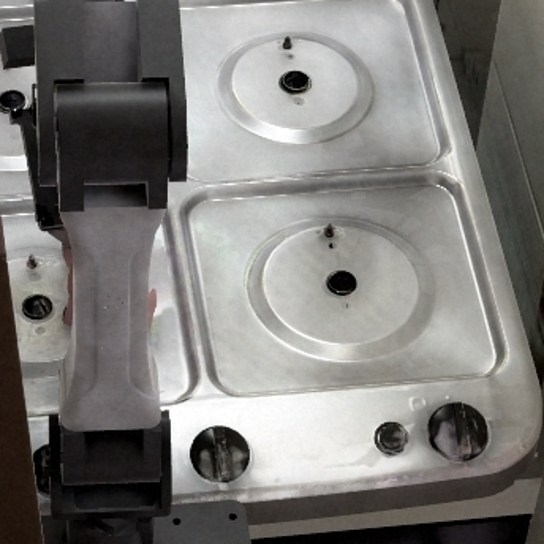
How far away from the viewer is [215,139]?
7.389ft

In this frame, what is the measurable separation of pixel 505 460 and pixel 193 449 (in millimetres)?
242

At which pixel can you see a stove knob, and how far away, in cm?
(465, 438), 203.8 cm

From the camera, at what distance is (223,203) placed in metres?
2.204

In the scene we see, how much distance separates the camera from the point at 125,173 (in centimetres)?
160.4

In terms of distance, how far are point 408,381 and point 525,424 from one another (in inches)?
3.87

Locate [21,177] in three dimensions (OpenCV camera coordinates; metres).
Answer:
(-0.209, -0.078, 2.210)

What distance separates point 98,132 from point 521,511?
66.8 cm

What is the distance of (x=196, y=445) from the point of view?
6.645ft

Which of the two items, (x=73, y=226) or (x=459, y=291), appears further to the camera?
(x=459, y=291)

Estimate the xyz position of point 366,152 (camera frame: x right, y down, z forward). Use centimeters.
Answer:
(8.0, -10.1, 225.3)

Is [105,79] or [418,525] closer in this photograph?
[105,79]

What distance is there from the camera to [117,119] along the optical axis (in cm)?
159.1

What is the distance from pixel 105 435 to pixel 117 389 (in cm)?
5.1

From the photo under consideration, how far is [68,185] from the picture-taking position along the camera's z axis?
1605 mm

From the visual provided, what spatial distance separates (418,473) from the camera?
2.040m

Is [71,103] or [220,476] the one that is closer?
[71,103]

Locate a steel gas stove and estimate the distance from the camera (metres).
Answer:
(497, 495), 2.096 metres

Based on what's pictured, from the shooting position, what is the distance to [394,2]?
93.47 inches
